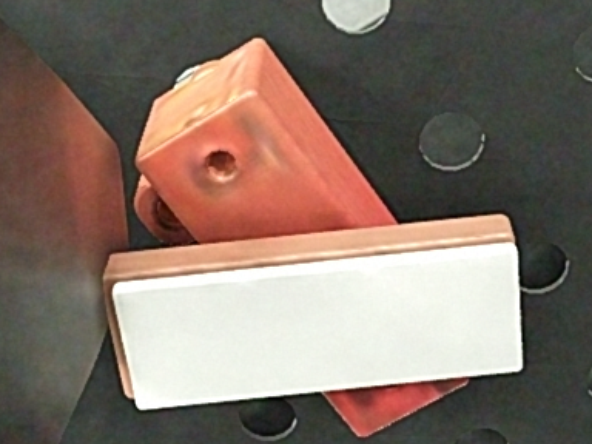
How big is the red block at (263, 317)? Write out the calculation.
Physical size ≈ 3.2 cm
Opposite edges: (111, 333), (519, 291)
Size in pixels = √((519 − 111)² + (333 − 291)²) = 410 px
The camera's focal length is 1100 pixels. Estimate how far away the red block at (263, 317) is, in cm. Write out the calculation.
Distance = focal length × physical size / size in pixels = 1100 × 3.2 / 410 = 8.6 cm
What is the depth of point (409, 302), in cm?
8.6
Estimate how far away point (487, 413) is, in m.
0.113
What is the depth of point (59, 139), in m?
0.074
